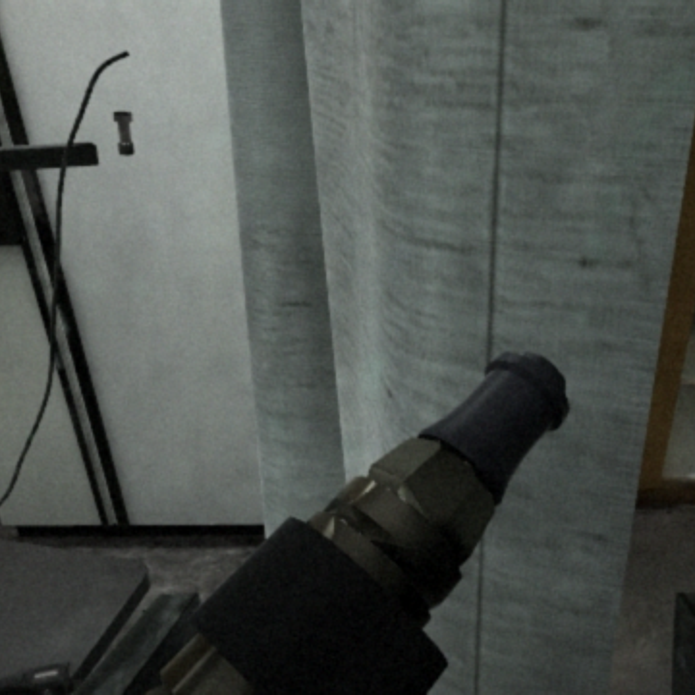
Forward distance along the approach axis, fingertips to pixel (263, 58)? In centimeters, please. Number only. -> 20.4
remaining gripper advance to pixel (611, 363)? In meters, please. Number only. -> 0.017
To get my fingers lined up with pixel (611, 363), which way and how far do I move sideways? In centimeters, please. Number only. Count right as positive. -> 3.7
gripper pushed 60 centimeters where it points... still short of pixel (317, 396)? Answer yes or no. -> No
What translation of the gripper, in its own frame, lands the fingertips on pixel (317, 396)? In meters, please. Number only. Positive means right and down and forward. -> [-0.069, 0.014, 0.259]
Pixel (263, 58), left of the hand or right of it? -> left
